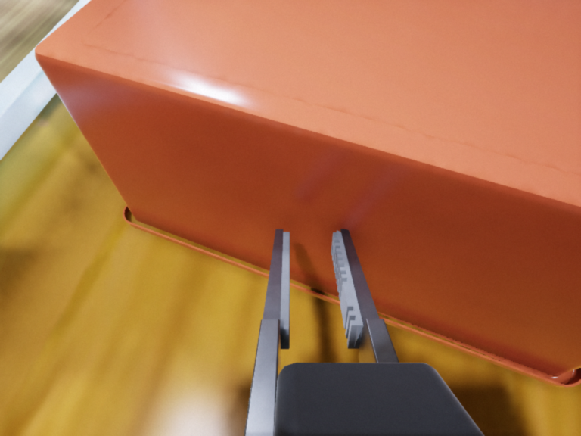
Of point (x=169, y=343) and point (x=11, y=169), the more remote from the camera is point (x=11, y=169).
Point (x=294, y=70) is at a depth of 12.2 cm.
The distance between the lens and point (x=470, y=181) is 10.0 cm.
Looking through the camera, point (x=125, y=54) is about 12.8 cm away.
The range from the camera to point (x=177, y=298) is 21.5 cm.
